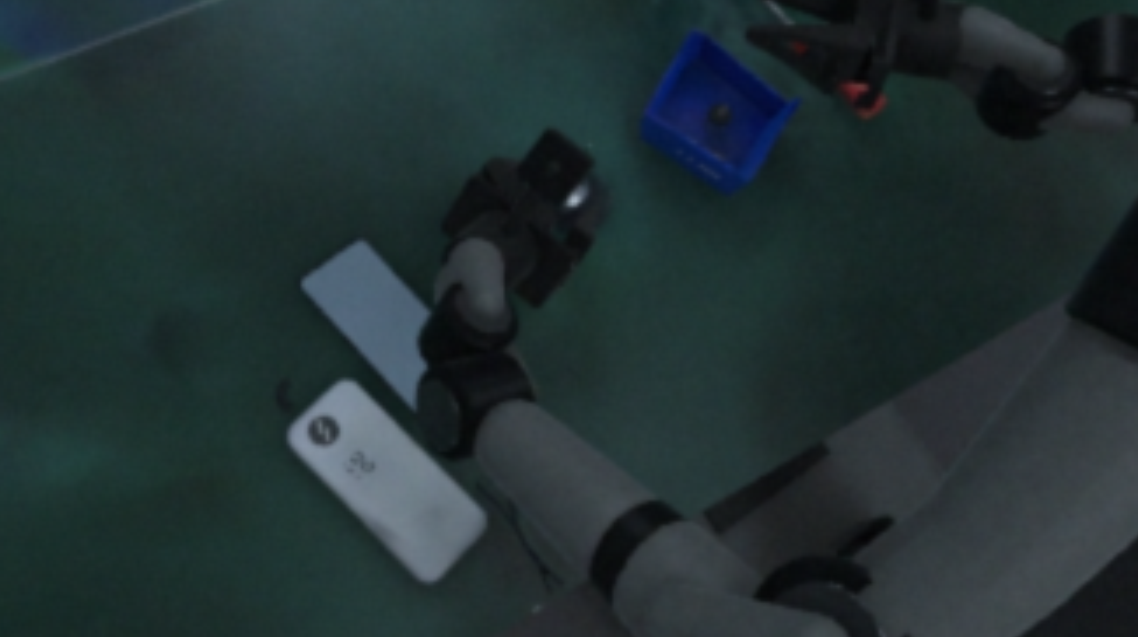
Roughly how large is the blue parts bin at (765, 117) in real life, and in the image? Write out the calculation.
Real size ≈ 11.4 cm
Opposite edges: (661, 78), (769, 150)
Size in the image = √((769 − 661)² + (150 − 78)²) = 130 px
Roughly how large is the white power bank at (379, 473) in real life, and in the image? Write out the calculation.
Real size ≈ 16.2 cm
Opposite edges: (311, 406), (462, 556)
Size in the image = √((462 − 311)² + (556 − 406)²) = 213 px
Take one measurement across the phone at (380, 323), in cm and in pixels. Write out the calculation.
Real size ≈ 6.7 cm
Opposite edges: (353, 349), (414, 294)
Size in the image = √((414 − 353)² + (349 − 294)²) = 82 px
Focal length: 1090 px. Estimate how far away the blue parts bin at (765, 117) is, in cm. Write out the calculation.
Distance = focal length × real size / size in the image = 1090 × 11.4 / 130 = 95.6 cm
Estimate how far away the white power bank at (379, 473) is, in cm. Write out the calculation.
Distance = focal length × real size / size in the image = 1090 × 16.2 / 213 = 82.9 cm
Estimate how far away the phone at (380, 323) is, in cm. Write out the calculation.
Distance = focal length × real size / size in the image = 1090 × 6.7 / 82 = 89.1 cm
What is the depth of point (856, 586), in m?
0.500
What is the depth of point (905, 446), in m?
1.505
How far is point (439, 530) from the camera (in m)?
0.826
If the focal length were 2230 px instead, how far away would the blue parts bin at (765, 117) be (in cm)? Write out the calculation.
Distance = focal length × real size / size in the image = 2230 × 11.4 / 130 = 195.6 cm
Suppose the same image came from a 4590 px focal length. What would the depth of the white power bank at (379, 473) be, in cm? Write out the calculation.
Distance = focal length × real size / size in the image = 4590 × 16.2 / 213 = 349.1 cm
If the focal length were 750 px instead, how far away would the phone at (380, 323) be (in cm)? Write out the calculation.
Distance = focal length × real size / size in the image = 750 × 6.7 / 82 = 61.3 cm
